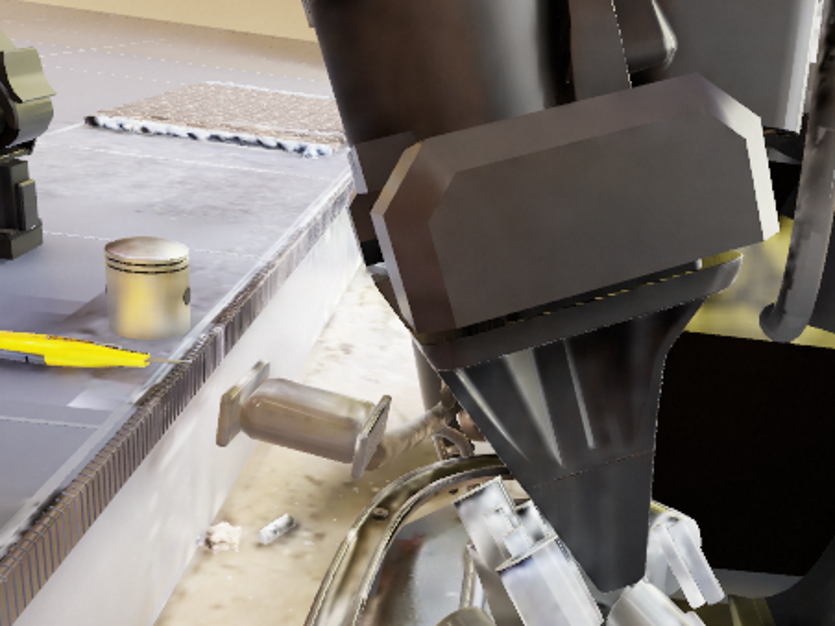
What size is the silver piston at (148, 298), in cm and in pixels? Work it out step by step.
Actual span ≈ 7.6 cm
Edges: (145, 236), (150, 339)
Apparent span = sqrt((150 - 145)^2 + (339 - 236)^2) = 103 px
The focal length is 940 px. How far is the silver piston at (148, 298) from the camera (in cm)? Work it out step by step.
Distance = focal length * actual span / apparent span = 940 * 7.6 / 103 = 69.4 cm
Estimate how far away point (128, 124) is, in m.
1.430
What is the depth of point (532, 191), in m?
0.138
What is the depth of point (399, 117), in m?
0.199
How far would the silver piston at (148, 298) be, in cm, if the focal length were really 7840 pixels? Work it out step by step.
Distance = focal length * actual span / apparent span = 7840 * 7.6 / 103 = 578.5 cm
